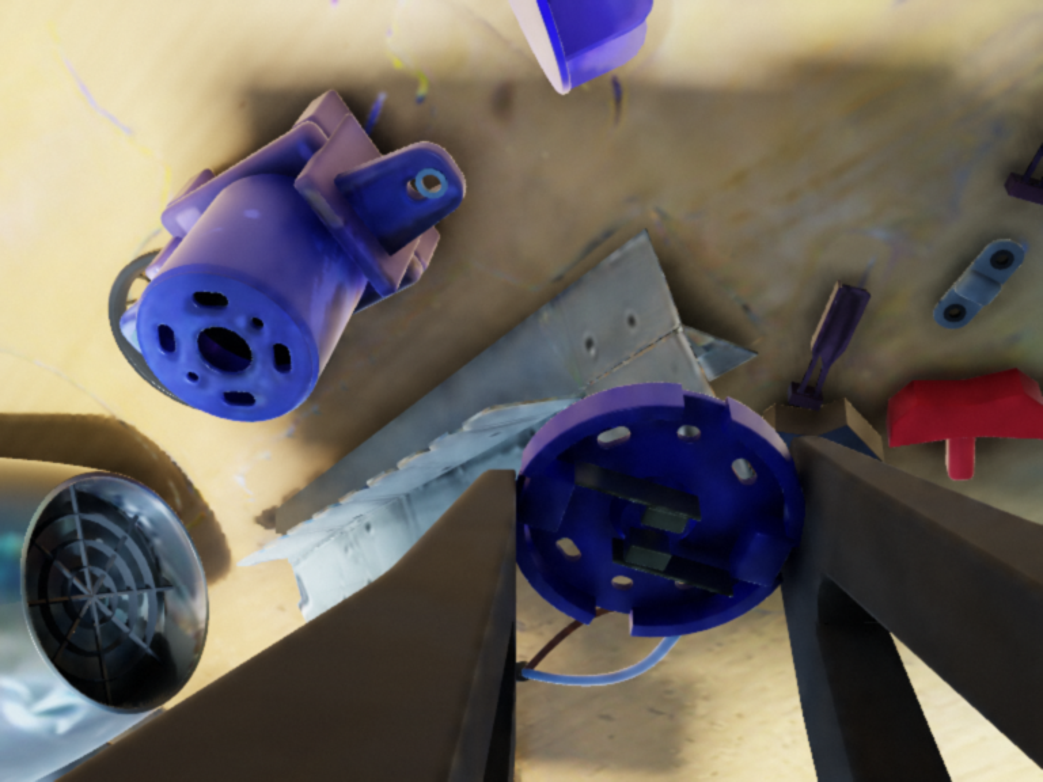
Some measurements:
Q: What's your best estimate of how long the small cord clamp at x=975, y=287 is in centimeters? Tell me briefly.
A: Probably 1.9 cm.
Q: I'm curious how wide the blue-purple motor housing at x=323, y=249 is. Use centimeters. Tell me briefly.
A: roughly 5.2 cm
Q: How much is the distance from the red switch button at x=968, y=412 to the blue round motor end cap at x=641, y=478 in centimeters? Tell me briefly.
A: Roughly 11.5 cm.
